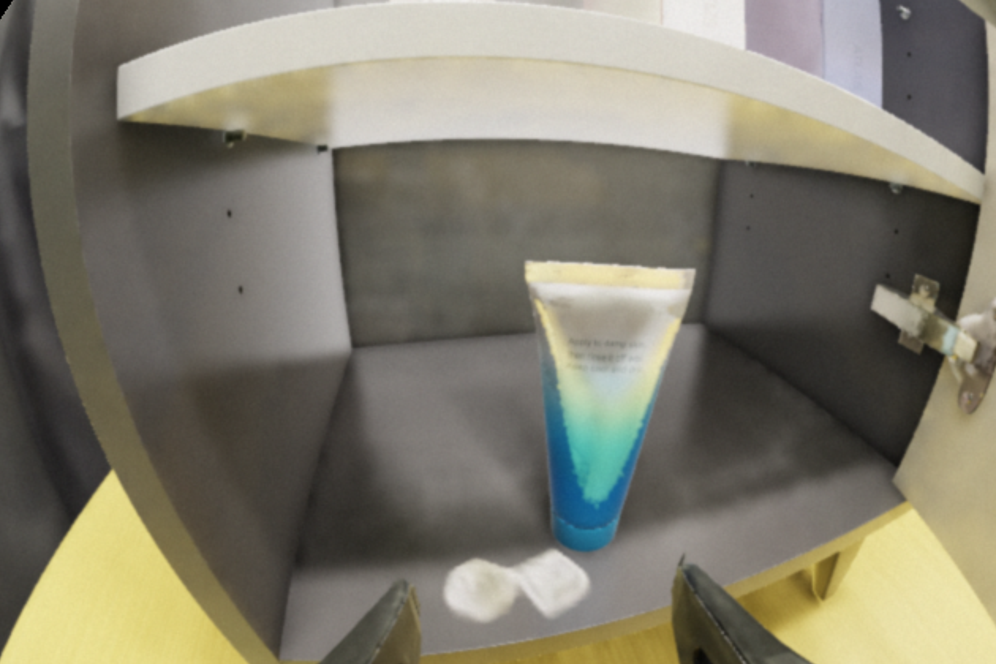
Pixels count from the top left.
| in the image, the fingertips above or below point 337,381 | Below. |
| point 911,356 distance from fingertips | 28.0 cm. |
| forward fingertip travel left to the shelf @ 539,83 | 6.8 cm. |
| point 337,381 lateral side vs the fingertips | Left. |
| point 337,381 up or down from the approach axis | Down. |
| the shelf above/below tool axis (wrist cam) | Up 11.4 cm. |
